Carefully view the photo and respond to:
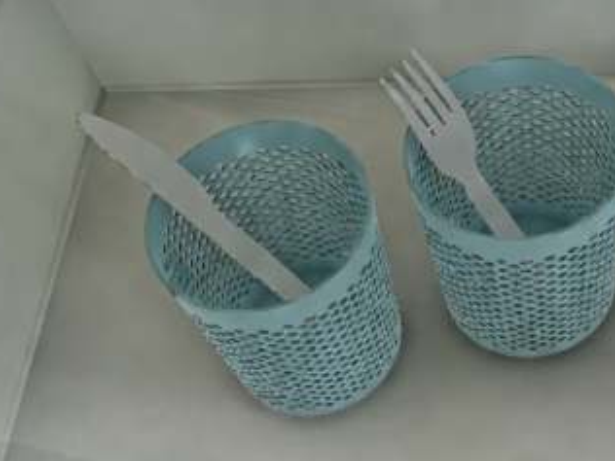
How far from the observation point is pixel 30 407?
52.4 centimetres

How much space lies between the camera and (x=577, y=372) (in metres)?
0.468

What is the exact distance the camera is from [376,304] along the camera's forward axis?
0.440 metres

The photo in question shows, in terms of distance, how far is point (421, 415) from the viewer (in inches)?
18.67

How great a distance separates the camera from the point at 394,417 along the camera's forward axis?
47.7 cm

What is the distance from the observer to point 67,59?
0.590 meters

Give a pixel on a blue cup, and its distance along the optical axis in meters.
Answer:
(479, 290), 0.431 meters

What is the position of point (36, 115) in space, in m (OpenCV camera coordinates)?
(-0.136, -0.057, 0.557)

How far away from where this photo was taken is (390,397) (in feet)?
1.583

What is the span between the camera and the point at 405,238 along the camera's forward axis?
52.9 cm

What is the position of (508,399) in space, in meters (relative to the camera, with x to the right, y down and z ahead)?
(0.092, 0.077, 0.468)
